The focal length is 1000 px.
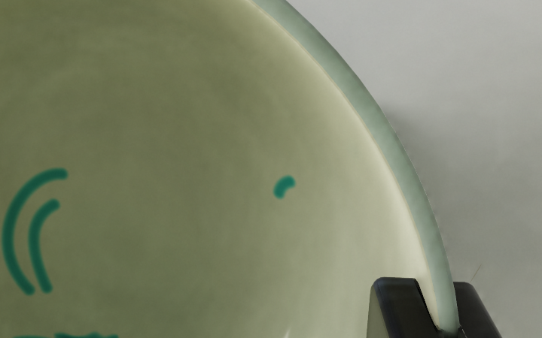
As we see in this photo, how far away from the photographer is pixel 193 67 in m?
0.210

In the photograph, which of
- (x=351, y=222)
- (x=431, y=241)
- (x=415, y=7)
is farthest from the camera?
(x=415, y=7)

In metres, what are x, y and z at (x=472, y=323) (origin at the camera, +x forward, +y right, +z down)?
(0.151, 0.030, 0.023)

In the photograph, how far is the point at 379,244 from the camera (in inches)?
7.60

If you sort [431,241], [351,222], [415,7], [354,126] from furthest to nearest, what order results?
[415,7]
[351,222]
[354,126]
[431,241]

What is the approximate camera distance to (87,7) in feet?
0.673

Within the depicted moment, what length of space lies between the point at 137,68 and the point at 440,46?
8.6 centimetres

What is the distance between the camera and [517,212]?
265mm

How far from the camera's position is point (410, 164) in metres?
0.143

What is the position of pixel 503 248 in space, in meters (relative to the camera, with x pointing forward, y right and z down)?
(0.268, 0.062, 0.021)

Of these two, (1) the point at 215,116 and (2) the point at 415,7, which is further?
(2) the point at 415,7

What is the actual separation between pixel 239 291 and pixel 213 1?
0.071m

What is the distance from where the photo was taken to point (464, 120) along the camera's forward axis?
262 mm

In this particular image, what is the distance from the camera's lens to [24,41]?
0.213m

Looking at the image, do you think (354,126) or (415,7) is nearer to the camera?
(354,126)

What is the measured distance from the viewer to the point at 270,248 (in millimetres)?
220

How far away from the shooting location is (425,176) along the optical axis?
268mm

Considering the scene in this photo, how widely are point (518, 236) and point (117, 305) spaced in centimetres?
10.7

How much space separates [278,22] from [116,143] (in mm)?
92

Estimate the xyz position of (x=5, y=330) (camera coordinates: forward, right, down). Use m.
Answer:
(0.236, -0.063, 0.039)

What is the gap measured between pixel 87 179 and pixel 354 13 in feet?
0.275

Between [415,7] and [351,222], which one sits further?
[415,7]
